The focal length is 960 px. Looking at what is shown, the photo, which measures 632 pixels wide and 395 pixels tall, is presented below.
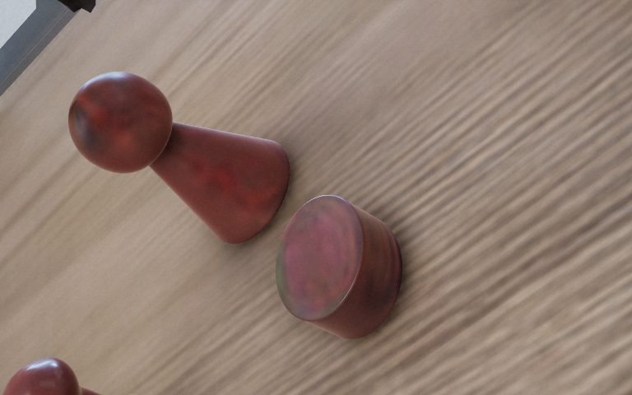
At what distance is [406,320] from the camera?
0.264 metres

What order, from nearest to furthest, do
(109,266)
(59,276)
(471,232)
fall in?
(471,232)
(109,266)
(59,276)

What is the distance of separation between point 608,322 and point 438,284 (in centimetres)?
5.3

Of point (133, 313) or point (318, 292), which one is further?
point (133, 313)

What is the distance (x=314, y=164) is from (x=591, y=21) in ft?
0.335

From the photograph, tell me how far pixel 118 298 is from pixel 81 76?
0.483ft

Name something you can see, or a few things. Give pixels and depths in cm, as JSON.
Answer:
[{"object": "short maroon cylinder", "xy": [352, 293], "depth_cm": 25.8}, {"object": "red cone-shaped pawn", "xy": [250, 183], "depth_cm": 31.6}]

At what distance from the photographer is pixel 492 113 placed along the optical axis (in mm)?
272

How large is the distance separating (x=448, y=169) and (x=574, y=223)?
0.157 feet

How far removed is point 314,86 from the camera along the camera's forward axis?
336 millimetres

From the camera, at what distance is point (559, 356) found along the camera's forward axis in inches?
8.92

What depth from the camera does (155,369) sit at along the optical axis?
33.5 centimetres

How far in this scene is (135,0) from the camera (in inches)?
18.30

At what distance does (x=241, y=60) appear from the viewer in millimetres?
376

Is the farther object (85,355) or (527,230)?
(85,355)

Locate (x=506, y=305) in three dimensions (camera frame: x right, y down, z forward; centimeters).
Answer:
(4.8, 2.7, 24.3)

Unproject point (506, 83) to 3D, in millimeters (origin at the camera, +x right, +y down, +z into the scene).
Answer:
(54, -32, 273)

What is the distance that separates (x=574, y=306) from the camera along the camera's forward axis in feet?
0.752
